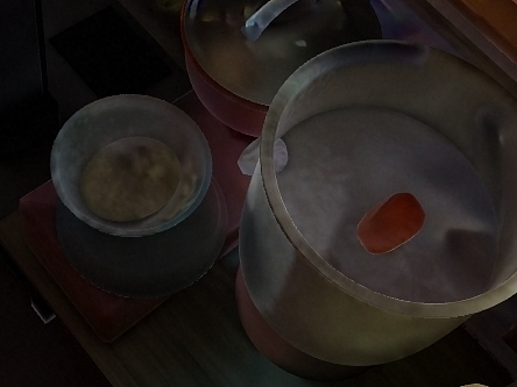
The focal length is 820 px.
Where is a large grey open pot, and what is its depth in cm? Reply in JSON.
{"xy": [285, 287], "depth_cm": 94.0}
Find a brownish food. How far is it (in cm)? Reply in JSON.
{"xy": [150, 167], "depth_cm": 109.8}
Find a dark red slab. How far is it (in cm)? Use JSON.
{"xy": [112, 319], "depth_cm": 108.9}
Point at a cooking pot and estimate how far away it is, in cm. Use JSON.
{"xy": [222, 107], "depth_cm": 114.7}
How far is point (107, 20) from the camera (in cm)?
162.0
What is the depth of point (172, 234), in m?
1.103
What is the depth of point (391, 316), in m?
0.861
